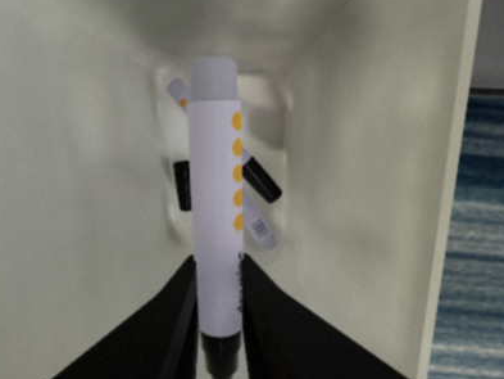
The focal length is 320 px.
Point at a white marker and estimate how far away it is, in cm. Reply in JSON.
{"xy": [213, 108], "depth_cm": 8.9}
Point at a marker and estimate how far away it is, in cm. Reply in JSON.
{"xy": [268, 238], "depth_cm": 27.4}
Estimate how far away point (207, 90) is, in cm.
9.0
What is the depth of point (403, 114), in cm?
10.2
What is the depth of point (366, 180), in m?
0.13
